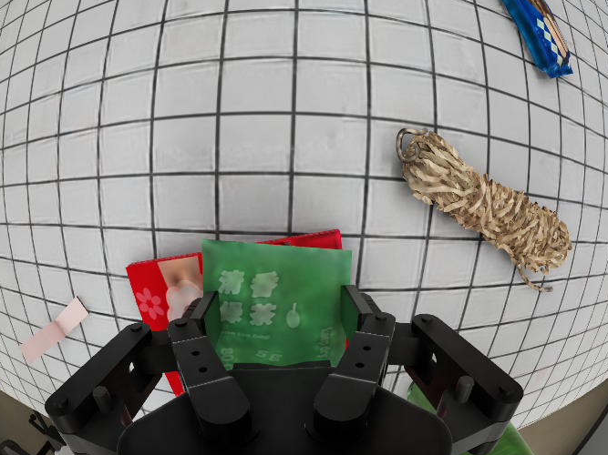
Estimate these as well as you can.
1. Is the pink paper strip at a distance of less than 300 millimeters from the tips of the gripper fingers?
yes
